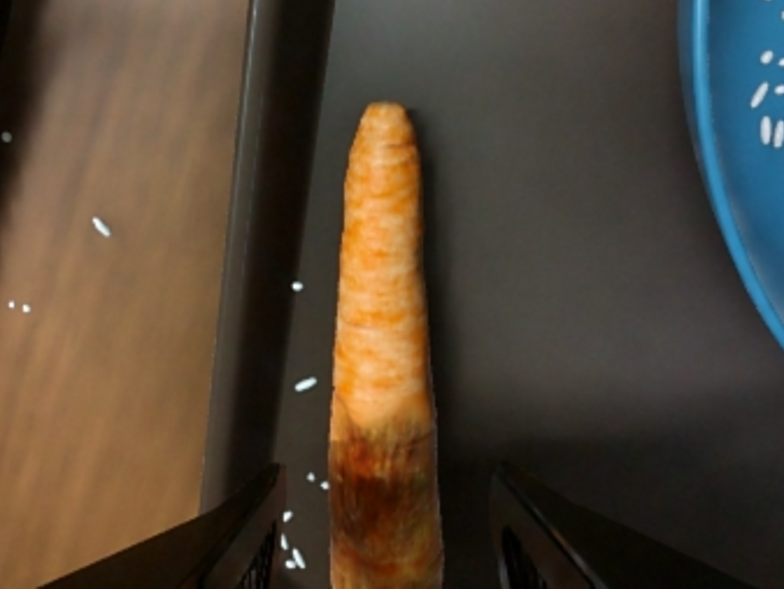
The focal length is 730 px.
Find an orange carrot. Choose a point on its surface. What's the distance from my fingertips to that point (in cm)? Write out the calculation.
Where the fingertips would meet: pixel (381, 485), depth ~ 16.0 cm
Orange carrot: pixel (382, 427), depth ~ 15.8 cm
Ahead = object depth - fingertip depth = 15.8 - 16.0 = -0.2 cm
Right of the fingertips ~ 0.0 cm
Down from the fingertips ~ -1.3 cm
Total distance = sqrt(ahead**2 + right**2 + down**2) = sqrt((-0.2)**2 + 0.0**2 + (-1.3)**2) = 1.3 cm
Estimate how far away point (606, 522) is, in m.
0.12
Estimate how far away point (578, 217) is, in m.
0.17
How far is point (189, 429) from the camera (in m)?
0.19
